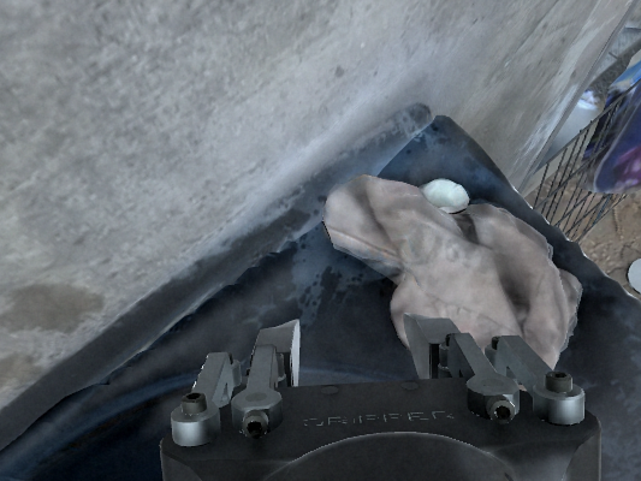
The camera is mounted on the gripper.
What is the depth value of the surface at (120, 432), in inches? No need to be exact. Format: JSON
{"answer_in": 14}
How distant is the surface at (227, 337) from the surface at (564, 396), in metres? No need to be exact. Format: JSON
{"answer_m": 0.25}
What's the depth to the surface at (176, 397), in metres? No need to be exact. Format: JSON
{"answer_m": 0.35}
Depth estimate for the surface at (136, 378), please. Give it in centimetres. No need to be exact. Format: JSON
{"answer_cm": 33}
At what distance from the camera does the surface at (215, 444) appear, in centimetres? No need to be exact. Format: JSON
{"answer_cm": 11}
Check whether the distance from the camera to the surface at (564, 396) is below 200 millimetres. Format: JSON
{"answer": true}
